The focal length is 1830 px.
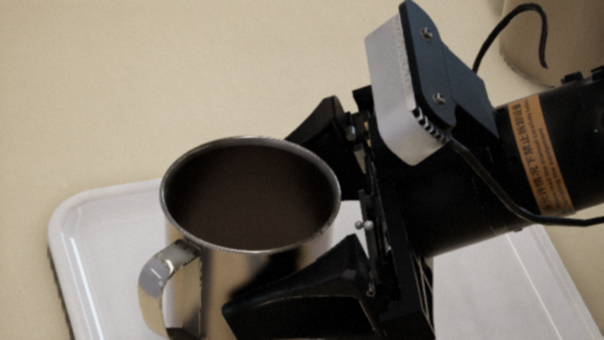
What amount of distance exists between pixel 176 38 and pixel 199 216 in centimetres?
24.0

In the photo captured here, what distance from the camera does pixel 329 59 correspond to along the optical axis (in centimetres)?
110.4

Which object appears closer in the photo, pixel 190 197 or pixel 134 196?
pixel 190 197

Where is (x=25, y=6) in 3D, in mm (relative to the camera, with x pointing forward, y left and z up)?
(1119, 169, 100)

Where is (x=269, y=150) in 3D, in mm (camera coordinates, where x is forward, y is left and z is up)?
(877, 16, 9)

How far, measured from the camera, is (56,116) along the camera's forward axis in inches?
41.39

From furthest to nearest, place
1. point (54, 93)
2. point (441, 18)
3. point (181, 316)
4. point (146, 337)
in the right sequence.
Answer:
point (441, 18) → point (54, 93) → point (146, 337) → point (181, 316)

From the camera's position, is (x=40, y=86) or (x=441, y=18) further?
(x=441, y=18)

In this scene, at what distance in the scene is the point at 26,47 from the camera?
1.092 m

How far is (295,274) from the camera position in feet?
2.684

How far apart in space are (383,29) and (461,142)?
6.0 centimetres

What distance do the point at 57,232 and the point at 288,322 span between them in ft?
0.616

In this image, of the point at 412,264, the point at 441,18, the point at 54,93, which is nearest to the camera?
the point at 412,264

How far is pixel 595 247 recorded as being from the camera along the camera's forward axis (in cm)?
100.7

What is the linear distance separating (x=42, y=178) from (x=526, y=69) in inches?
11.72

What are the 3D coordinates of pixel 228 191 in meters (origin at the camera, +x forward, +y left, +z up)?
(0.892, 0.036, -0.010)

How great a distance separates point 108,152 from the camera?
40.68 inches

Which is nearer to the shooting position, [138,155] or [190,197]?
[190,197]

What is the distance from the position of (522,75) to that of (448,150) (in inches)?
12.01

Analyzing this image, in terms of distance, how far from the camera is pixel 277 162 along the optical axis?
880 mm

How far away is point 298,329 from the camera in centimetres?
83.4

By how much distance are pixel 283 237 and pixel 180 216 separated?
58mm

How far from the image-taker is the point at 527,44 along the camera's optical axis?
3.571 ft
